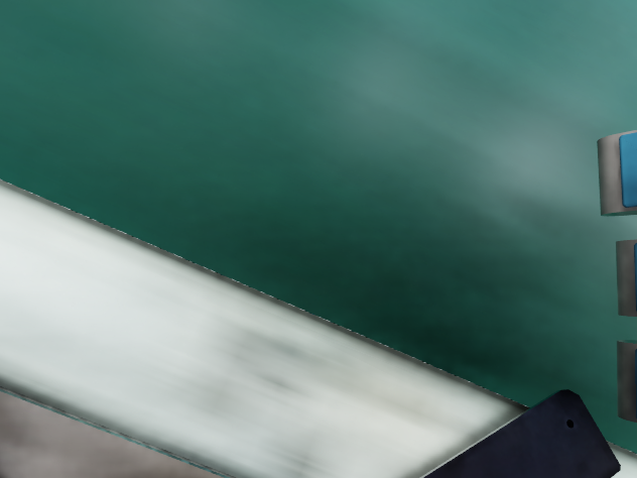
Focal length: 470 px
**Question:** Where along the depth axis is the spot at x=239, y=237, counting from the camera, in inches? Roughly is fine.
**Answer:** The spot at x=239, y=237 sits about 7 inches away.

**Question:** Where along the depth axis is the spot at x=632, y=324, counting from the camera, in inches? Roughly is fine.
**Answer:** The spot at x=632, y=324 sits about 8 inches away.

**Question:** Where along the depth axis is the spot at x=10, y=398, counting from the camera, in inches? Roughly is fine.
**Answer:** The spot at x=10, y=398 sits about 5 inches away.

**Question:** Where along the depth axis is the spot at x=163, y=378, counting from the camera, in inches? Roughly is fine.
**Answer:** The spot at x=163, y=378 sits about 5 inches away.

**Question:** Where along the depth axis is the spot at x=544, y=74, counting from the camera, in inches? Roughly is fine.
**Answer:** The spot at x=544, y=74 sits about 10 inches away.

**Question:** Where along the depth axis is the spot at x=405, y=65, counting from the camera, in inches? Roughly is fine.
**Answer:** The spot at x=405, y=65 sits about 9 inches away.

